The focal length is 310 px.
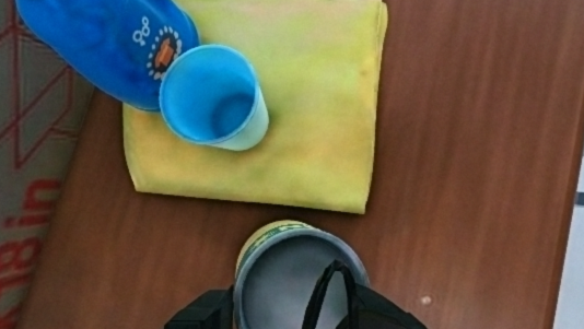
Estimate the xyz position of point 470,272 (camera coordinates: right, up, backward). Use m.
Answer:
(0.114, -0.068, -0.199)

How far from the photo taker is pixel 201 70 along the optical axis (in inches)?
6.54

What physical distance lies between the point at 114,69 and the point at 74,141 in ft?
0.362

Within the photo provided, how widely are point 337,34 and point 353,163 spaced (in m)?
0.089

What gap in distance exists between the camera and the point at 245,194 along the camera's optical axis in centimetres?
20.0

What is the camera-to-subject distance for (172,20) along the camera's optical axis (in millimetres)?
174

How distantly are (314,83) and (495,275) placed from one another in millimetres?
169

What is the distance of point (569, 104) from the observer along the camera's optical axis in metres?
0.201

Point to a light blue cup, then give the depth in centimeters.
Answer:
(214,77), 17.7 centimeters

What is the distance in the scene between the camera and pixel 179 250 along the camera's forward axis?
213 millimetres

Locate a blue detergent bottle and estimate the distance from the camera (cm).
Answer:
(89,9), 12.1 cm

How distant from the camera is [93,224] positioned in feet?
0.719

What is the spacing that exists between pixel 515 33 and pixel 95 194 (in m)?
0.315

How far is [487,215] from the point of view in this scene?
200 millimetres

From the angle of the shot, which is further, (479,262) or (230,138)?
(479,262)

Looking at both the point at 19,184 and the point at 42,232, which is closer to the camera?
the point at 19,184

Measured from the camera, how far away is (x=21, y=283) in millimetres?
213

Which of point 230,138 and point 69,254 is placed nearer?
point 230,138

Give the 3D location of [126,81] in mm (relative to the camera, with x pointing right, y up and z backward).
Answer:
(-86, 43, -156)
